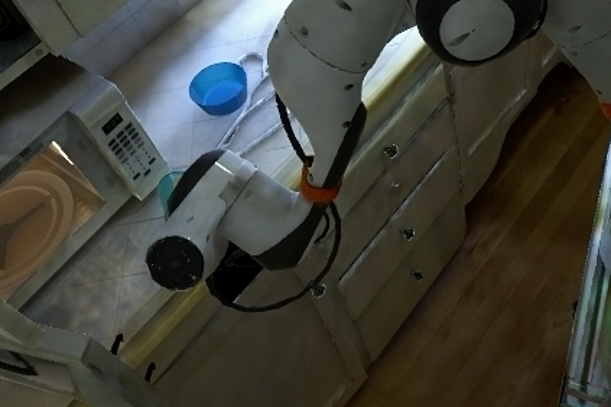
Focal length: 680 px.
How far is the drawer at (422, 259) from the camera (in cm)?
188.8
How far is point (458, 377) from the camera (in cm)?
183.7
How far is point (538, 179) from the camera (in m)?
2.174
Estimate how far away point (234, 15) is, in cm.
156.4
